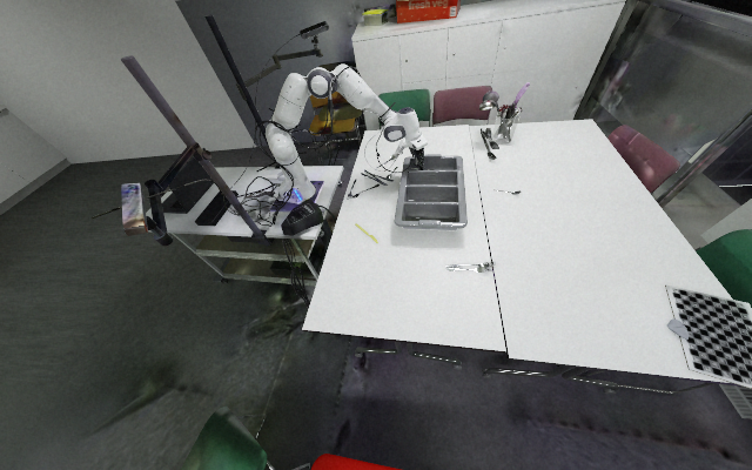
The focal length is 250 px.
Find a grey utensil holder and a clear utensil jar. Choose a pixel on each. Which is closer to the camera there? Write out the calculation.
Grey utensil holder: at (429, 203), depth ≈ 118.2 cm
Clear utensil jar: at (508, 126), depth ≈ 146.7 cm
Comparison: 118.2 < 146.7
Closer: grey utensil holder
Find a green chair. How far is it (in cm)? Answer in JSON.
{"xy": [220, 445], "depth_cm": 99.6}
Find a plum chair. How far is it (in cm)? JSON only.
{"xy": [464, 107], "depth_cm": 214.5}
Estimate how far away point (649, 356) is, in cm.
77.5
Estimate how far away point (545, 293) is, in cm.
94.2
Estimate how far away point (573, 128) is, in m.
1.556
